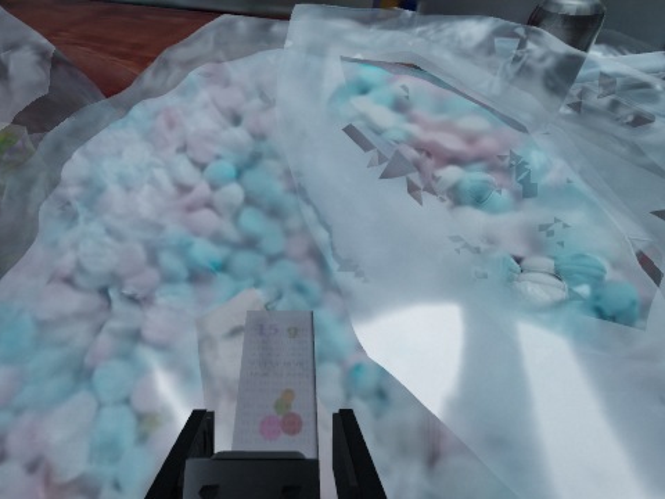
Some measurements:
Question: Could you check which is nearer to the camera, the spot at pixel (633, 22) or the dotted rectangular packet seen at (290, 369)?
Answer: The dotted rectangular packet seen at (290, 369)

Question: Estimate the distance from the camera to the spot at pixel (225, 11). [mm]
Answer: 1026 mm

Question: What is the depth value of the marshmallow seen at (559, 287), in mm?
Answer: 231 mm

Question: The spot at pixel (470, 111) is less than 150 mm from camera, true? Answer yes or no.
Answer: No

